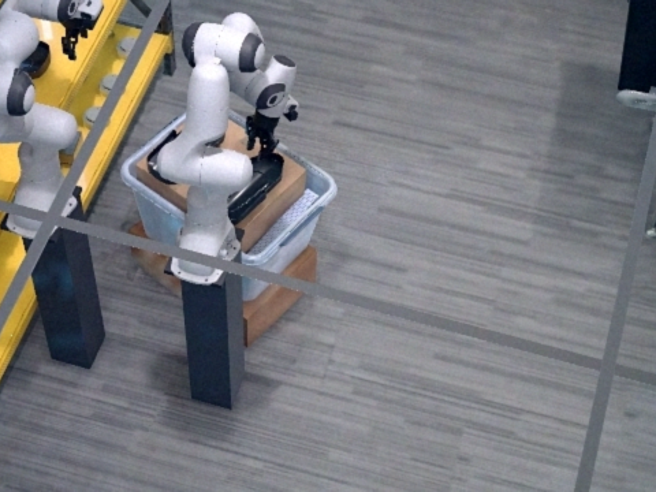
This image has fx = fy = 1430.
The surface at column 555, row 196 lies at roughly 5.26 m from the camera.
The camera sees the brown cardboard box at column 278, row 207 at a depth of 4.53 m.
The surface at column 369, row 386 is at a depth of 4.77 m.
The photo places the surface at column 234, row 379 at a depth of 4.60 m.
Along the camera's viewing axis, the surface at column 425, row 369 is 4.81 m out.
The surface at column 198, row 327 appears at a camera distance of 4.33 m.
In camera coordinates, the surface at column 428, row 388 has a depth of 4.77 m.
